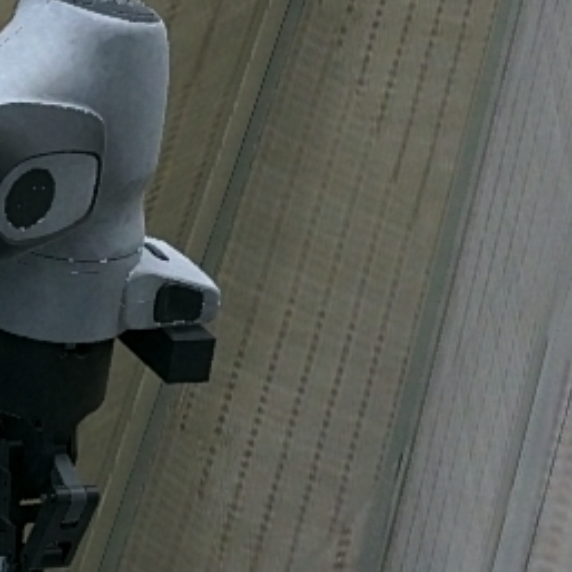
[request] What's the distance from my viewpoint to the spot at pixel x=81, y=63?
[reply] 2.21 m.
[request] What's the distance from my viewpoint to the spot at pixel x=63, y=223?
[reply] 2.21 m.
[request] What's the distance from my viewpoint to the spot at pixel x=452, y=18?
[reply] 3.42 m.
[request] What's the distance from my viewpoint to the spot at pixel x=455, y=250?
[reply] 3.36 m.
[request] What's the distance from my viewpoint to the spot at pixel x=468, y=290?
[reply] 3.30 m.
